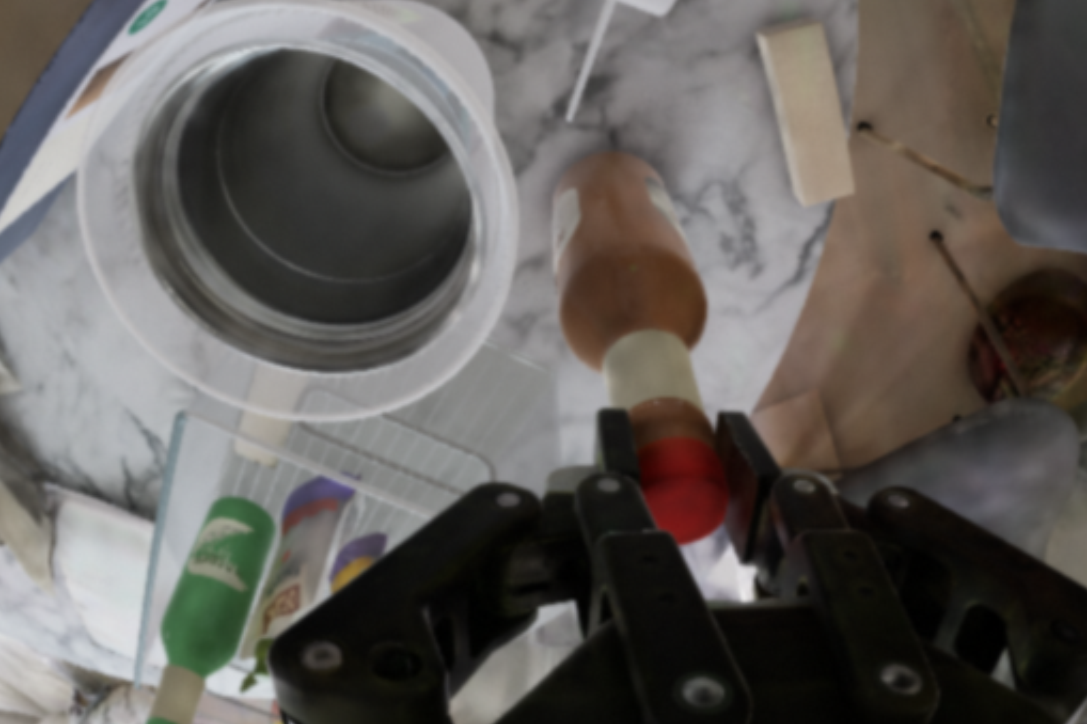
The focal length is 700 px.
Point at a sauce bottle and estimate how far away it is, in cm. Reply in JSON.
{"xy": [605, 223], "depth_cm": 22.4}
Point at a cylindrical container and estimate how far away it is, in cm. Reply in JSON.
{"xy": [347, 178], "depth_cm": 26.8}
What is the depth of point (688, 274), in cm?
20.8
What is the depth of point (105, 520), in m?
0.426
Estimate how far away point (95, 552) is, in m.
0.442
